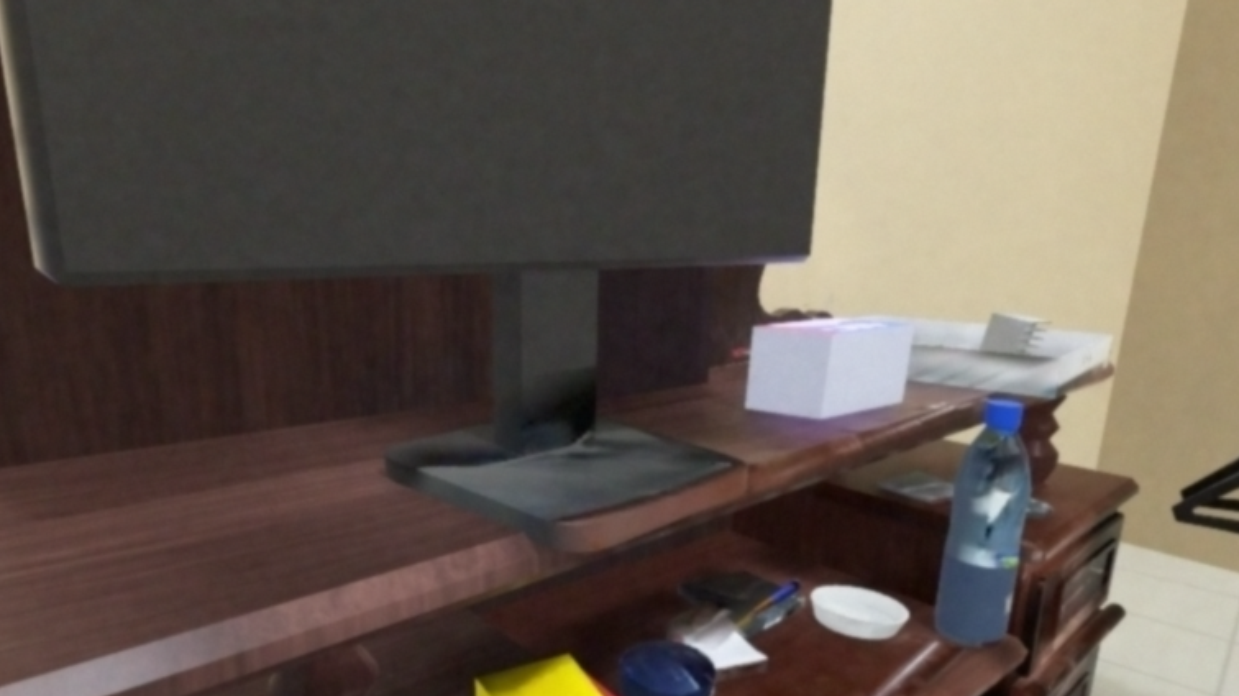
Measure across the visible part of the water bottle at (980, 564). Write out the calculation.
Actual size ~ 21.5 cm
Endpoints: (968, 646), (1001, 429)
Apparent size = sqrt((1001 - 968)**2 + (646 - 429)**2) = 219 px
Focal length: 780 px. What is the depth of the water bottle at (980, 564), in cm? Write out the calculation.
Depth = focal length * actual size / apparent size = 780 * 21.5 / 219 = 76.6 cm
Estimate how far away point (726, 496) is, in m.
0.45
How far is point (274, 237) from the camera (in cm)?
35.2
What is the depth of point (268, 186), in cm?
34.6
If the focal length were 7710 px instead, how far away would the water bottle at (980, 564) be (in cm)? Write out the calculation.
Depth = focal length * actual size / apparent size = 7710 * 21.5 / 219 = 756.9 cm
